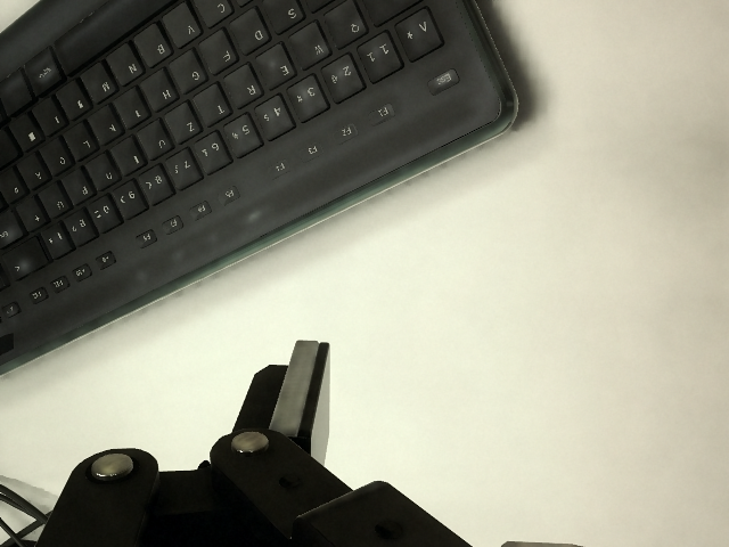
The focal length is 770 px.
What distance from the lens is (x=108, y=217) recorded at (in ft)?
1.295

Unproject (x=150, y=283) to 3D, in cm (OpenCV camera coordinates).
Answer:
(-11.0, 0.5, 39.8)

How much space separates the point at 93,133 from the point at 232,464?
319 mm

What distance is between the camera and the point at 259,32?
336 millimetres

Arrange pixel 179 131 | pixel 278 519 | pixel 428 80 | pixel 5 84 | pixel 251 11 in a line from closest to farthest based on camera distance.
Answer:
1. pixel 278 519
2. pixel 428 80
3. pixel 251 11
4. pixel 179 131
5. pixel 5 84

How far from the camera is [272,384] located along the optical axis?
14.2 cm

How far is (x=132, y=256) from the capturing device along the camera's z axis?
39.8 cm

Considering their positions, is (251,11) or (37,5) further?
(37,5)

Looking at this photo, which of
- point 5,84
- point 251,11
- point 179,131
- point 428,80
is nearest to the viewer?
point 428,80

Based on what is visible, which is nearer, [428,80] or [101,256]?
[428,80]

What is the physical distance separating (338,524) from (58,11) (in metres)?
0.361

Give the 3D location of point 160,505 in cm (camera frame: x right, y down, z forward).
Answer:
(-2.8, 3.2, 10.6)

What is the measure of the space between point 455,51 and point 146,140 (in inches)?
6.24

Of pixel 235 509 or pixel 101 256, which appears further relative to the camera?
pixel 101 256

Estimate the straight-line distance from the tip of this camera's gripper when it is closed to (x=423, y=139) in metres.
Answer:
0.171

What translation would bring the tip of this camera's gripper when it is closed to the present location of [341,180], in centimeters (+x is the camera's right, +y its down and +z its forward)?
(-4.6, -6.1, 17.2)

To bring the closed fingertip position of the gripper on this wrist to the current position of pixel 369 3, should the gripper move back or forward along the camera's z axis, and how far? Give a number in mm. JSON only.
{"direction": "forward", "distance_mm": 145}

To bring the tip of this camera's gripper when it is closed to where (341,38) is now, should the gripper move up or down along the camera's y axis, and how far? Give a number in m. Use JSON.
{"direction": "up", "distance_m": 0.118}

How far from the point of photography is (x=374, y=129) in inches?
12.92

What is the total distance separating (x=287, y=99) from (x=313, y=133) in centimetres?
1.9

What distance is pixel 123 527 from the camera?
0.095 m

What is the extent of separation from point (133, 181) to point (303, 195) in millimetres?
94

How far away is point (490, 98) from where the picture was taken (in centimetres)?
30.6

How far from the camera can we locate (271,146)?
13.76 inches

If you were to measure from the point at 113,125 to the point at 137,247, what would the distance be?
62 mm

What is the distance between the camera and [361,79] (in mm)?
323

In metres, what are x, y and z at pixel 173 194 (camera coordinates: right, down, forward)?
(-0.093, -0.039, 0.376)
